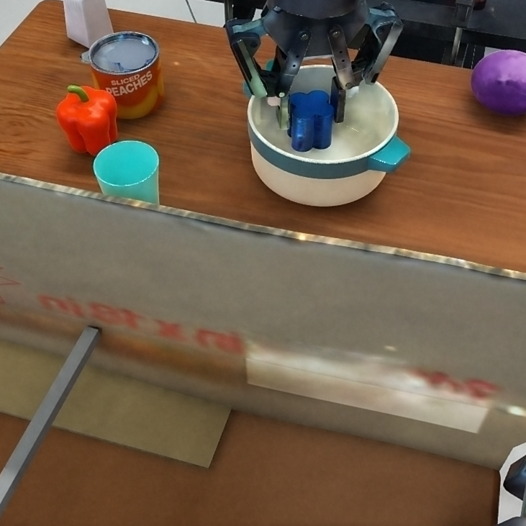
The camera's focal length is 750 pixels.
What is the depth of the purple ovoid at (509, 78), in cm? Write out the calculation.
Physical span ~ 6.0 cm
Edge pixels: (509, 49), (509, 115)
Span in the image = 115 - 49 = 66 px
Depth = focal length * physical span / span in the image = 750 * 6.0 / 66 = 68.2 cm
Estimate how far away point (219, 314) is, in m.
0.507
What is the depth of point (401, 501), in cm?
57.5
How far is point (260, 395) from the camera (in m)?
0.594
